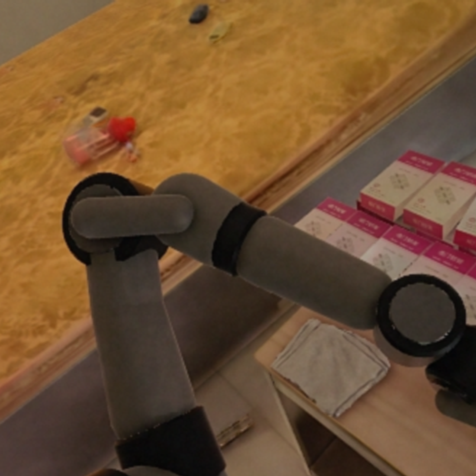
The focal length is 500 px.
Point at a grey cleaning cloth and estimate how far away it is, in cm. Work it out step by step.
Position in the image: (335, 372)
Edge pixels: (296, 333), (364, 391)
Size in pixels = sqrt((364 - 296)^2 + (391 - 333)^2) = 89 px
Real size: about 13.3 cm
Distance from the camera = focal length * real size / size in pixels = 500 * 13.3 / 89 = 74.7 cm
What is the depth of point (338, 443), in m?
1.086
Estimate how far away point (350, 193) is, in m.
1.347
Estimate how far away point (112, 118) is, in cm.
139.3
